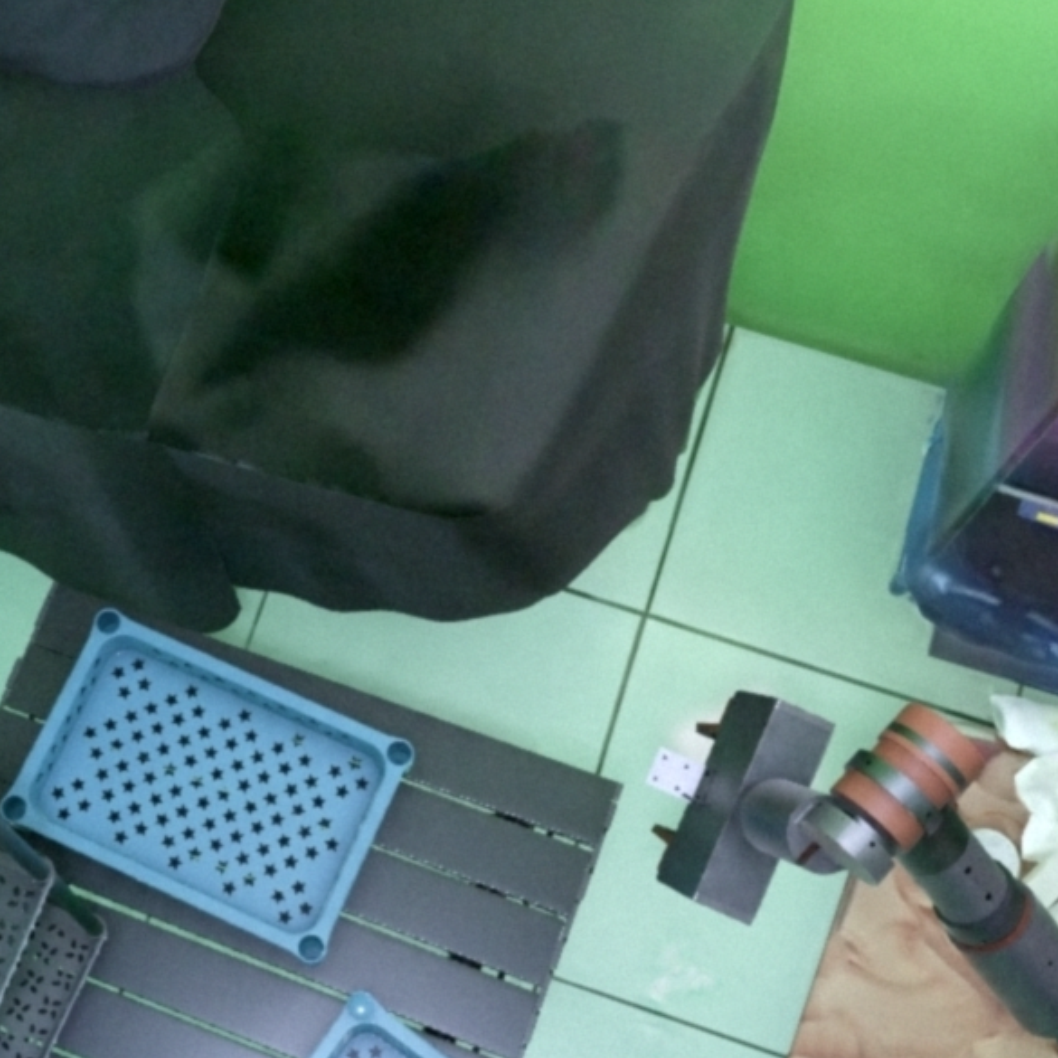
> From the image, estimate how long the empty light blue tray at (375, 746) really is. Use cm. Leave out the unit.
27
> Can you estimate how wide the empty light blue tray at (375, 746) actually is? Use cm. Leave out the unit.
18
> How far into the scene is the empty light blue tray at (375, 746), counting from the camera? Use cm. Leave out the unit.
158
